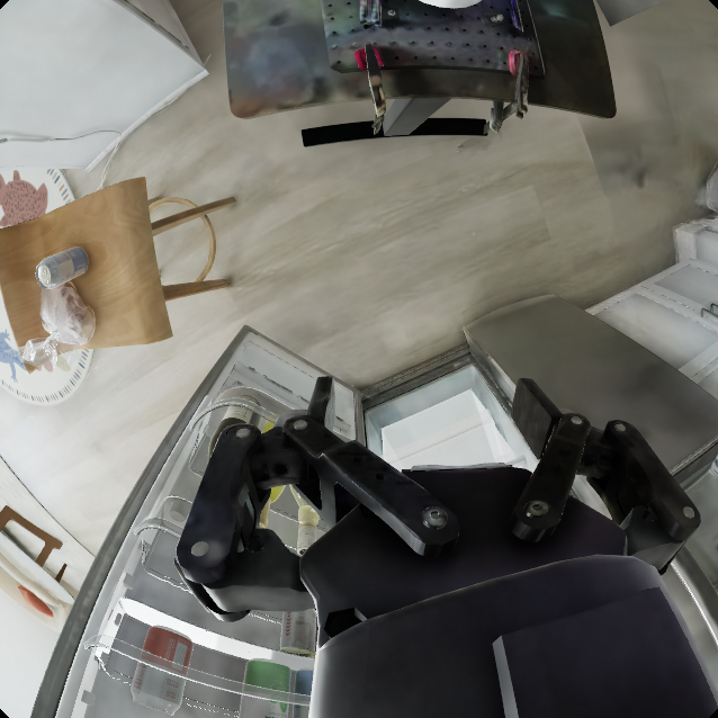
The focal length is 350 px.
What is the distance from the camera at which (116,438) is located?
150.8cm

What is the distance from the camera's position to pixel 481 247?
1.159 m

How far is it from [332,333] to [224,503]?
4.021 feet

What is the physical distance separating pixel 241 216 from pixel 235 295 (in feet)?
0.961

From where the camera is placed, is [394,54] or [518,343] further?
[518,343]

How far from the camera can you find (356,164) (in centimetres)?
103.0

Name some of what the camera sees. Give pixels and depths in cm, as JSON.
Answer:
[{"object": "plastic bag", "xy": [39, 352], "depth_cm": 41.8}, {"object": "wooden stool", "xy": [142, 313], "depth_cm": 62.4}, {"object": "drink can", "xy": [47, 278], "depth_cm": 46.9}]

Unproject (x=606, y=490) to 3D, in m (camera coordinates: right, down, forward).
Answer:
(0.092, 0.049, 0.100)

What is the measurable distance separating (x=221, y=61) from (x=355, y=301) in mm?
1044

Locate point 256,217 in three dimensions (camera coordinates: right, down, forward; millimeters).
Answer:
(-357, -490, 1096)

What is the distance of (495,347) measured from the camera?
1.020 meters

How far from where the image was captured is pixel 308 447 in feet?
0.328

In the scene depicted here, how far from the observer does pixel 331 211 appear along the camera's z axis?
3.602 feet

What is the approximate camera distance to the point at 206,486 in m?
0.081

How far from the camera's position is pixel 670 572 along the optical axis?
28.7 centimetres

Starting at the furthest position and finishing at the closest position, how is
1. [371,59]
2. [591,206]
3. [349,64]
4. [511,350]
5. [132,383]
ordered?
[132,383] → [591,206] → [511,350] → [349,64] → [371,59]

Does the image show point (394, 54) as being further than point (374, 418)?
No

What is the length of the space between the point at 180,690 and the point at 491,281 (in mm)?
1397
